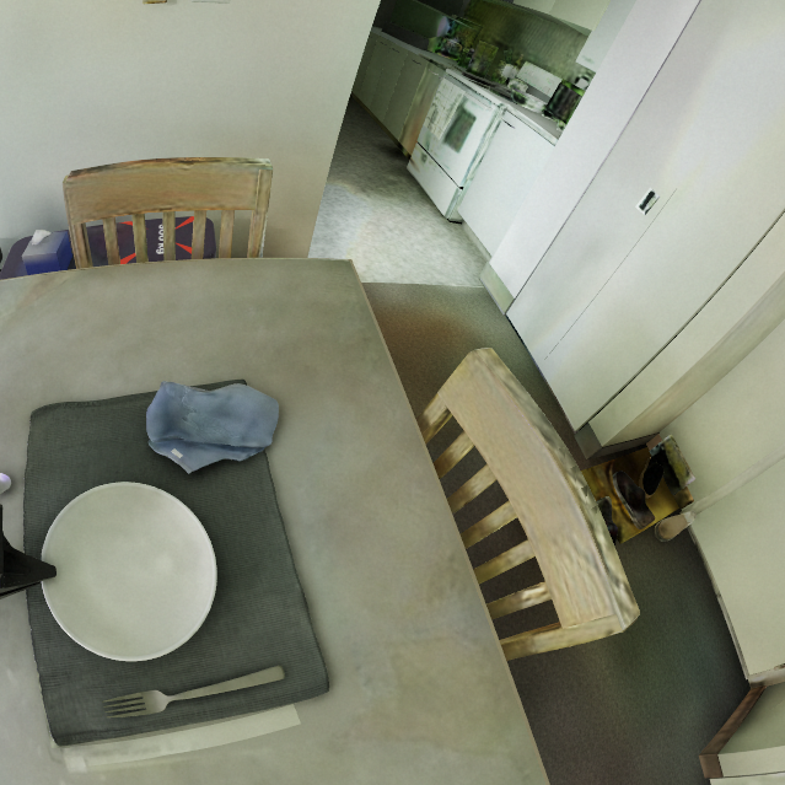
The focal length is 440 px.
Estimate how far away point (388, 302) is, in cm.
199.6
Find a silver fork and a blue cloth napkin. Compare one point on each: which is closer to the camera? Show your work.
Silver fork: pixel (161, 700), depth ≈ 34.4 cm
Blue cloth napkin: pixel (175, 418), depth ≈ 49.6 cm
Comparison: 34.4 < 49.6
Closer: silver fork
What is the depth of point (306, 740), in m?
0.371
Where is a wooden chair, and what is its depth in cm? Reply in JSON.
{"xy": [546, 511], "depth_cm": 53.2}
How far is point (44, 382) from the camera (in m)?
0.496
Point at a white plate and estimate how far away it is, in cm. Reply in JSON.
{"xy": [161, 566], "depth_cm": 40.8}
